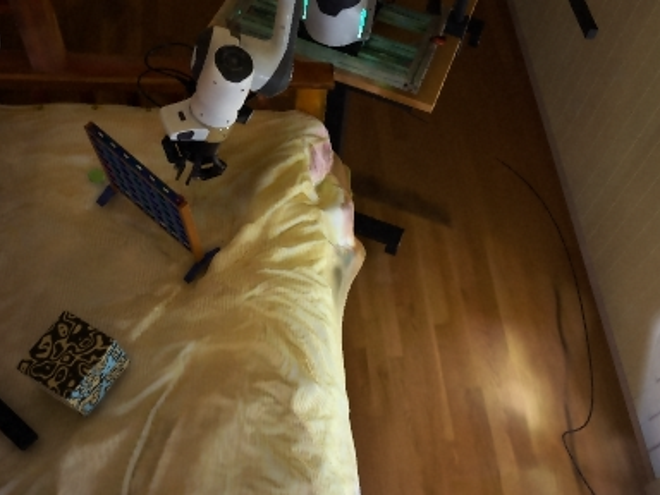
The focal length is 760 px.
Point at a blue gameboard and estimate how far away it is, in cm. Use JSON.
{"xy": [141, 183], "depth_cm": 140.4}
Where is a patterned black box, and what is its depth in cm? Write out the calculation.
Location: (73, 353)
Edge pixels: (42, 337), (107, 388)
Size in the image = sqrt((107 - 42)^2 + (388 - 337)^2) = 83 px
Physical size: about 14.8 cm
Distance from the camera = focal length * physical size / size in the image = 760 * 14.8 / 83 = 135.5 cm
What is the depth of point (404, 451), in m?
2.23
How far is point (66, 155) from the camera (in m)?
1.63
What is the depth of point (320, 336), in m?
1.55
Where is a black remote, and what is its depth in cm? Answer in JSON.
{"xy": [18, 430], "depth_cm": 132.7}
